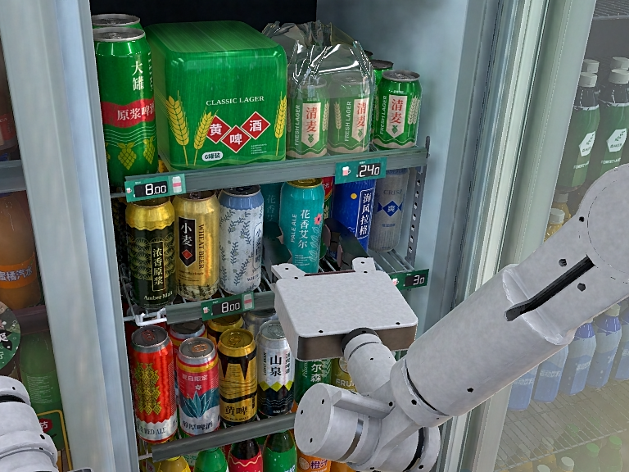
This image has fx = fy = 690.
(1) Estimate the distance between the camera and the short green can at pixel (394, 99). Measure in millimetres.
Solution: Estimated at 986mm.
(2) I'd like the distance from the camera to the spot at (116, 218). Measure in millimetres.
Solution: It's about 1064mm away.
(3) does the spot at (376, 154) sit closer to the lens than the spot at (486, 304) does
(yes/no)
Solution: no
